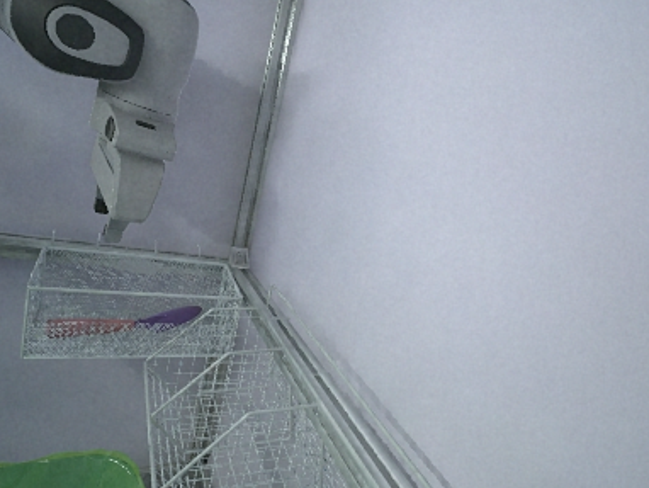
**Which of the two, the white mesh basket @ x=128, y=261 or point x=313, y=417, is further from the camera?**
the white mesh basket @ x=128, y=261

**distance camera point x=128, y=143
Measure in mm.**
509 mm

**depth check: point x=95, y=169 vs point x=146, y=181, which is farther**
point x=95, y=169

